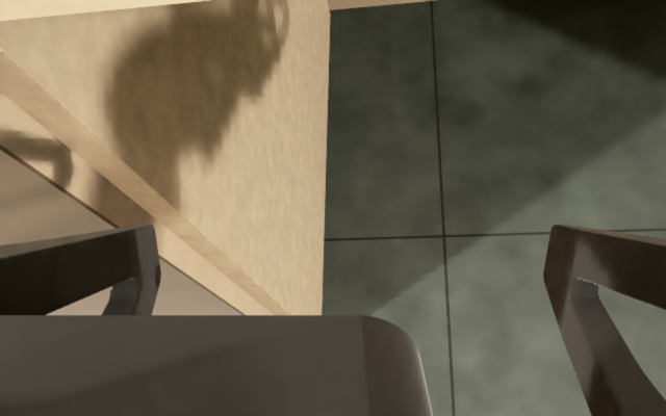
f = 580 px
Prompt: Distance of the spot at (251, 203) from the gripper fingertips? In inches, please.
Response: 15.1

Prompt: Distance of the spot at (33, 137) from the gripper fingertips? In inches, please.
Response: 7.4

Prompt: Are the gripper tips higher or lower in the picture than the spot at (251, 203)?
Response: lower

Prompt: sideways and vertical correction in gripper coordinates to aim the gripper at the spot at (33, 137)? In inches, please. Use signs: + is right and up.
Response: (-5.4, -0.5)

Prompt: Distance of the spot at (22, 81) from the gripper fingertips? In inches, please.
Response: 6.7

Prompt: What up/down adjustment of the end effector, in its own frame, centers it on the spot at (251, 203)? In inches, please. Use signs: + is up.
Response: -5.6

